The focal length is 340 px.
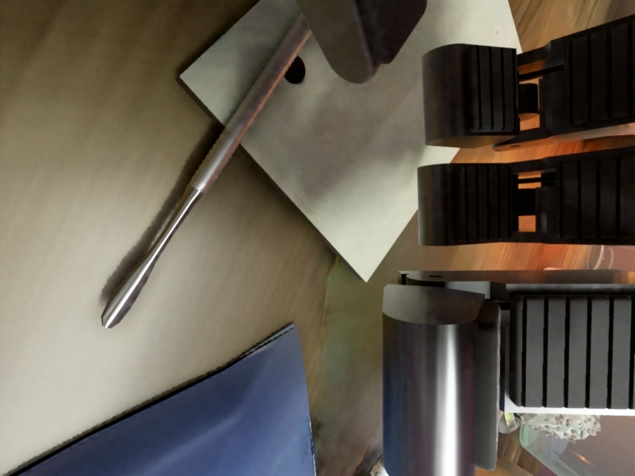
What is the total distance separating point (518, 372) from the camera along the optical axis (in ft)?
0.20

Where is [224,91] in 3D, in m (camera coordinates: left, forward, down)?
(0.028, 0.101, -0.043)

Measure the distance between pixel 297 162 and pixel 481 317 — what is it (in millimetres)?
86

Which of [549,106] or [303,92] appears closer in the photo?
[549,106]

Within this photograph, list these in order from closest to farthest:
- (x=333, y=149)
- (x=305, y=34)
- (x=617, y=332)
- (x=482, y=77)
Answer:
(x=617, y=332), (x=482, y=77), (x=305, y=34), (x=333, y=149)

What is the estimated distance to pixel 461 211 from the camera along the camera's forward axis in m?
0.09

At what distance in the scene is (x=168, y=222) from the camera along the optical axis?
9.6 centimetres

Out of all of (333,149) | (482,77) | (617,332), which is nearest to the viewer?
(617,332)

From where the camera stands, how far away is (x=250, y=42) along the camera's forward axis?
0.339ft

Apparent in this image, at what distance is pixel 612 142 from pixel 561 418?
202mm

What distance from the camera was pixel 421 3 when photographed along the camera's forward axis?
7.5 centimetres

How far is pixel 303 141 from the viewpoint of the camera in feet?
0.39

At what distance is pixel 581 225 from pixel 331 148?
0.262 feet

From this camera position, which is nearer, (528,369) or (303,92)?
(528,369)

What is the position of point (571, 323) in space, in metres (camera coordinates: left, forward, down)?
(-0.045, 0.061, 0.015)

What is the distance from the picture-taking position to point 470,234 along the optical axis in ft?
0.30

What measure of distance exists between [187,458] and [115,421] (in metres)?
0.03

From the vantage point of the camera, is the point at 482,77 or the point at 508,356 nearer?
the point at 508,356

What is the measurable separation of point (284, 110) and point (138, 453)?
116 millimetres

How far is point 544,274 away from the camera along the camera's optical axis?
7.4 cm

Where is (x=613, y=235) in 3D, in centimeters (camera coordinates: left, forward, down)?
(-7.4, 8.6, -0.1)

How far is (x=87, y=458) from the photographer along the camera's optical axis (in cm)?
9.8

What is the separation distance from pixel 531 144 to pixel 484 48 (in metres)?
0.04
